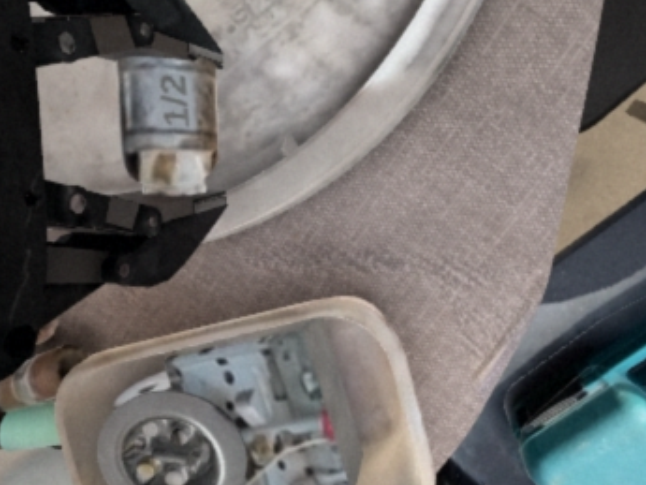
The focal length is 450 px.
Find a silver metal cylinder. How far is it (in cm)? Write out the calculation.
Location: (150, 135)
Endpoints: (166, 58), (169, 196)
Size in pixels = √((169 − 166)² + (196 − 58)²) = 138 px
Real size ≈ 4.3 cm
Distance = focal length × real size ÷ size in pixels = 450 × 4.3 ÷ 138 = 14.0 cm
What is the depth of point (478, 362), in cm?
21.8
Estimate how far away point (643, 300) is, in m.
0.418
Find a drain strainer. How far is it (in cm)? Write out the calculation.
Location: (199, 470)
Endpoints: (97, 455), (247, 455)
Size in pixels = 247 − 97 = 150 px
Real size ≈ 6.5 cm
Distance = focal length × real size ÷ size in pixels = 450 × 6.5 ÷ 150 = 19.5 cm
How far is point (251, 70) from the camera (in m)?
0.202
